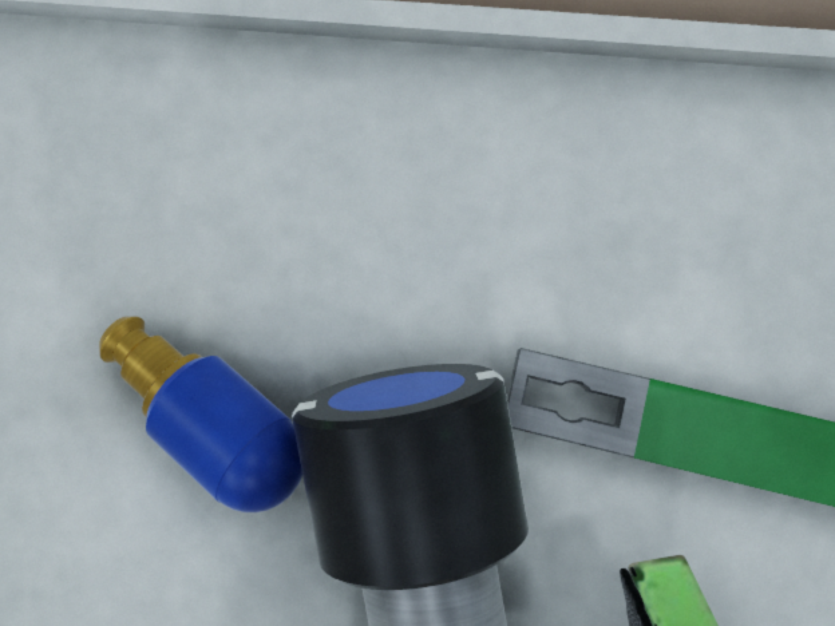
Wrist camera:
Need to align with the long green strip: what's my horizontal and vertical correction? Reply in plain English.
The horizontal and vertical correction to target the long green strip is 59 millimeters to the right and 10 millimeters up.
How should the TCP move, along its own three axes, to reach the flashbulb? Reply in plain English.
Reaching the flashbulb means the fingers travel 37 millimeters to the left, 17 millimeters up and 34 millimeters forward.
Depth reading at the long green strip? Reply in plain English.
Relative to the camera, the long green strip sits at a depth of 191 millimeters.
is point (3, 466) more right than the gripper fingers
No
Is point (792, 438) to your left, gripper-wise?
No
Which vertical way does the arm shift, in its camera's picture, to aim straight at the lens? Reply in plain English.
In the wrist camera image, pointing straight at the lens requires the gripper to move up.
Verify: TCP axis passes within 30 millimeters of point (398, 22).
No
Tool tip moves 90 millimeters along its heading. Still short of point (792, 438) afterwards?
No
